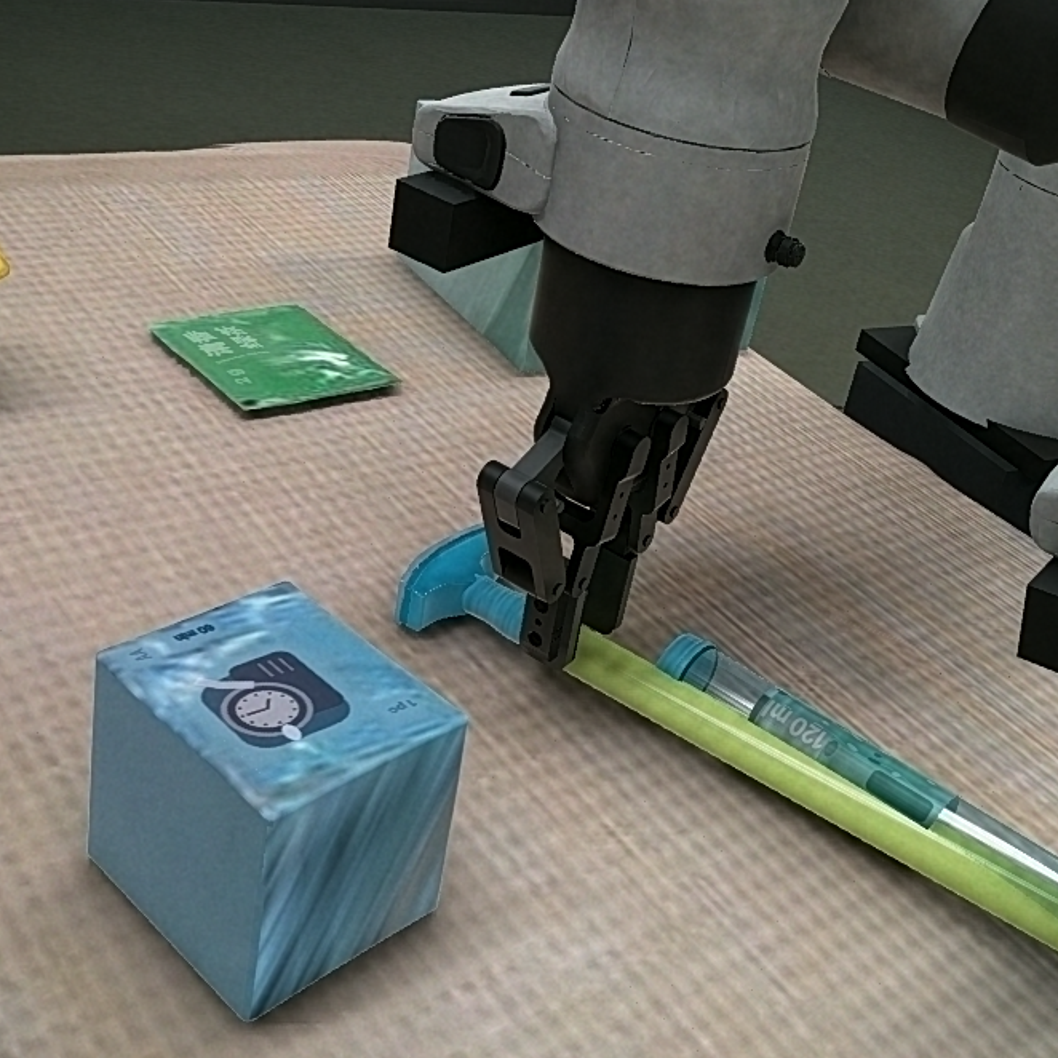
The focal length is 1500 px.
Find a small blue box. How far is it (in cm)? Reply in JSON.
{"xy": [314, 812], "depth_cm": 40.0}
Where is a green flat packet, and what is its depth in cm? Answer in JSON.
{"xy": [294, 365], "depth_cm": 75.9}
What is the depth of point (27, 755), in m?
0.497
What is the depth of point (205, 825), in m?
0.409
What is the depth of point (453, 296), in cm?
87.5
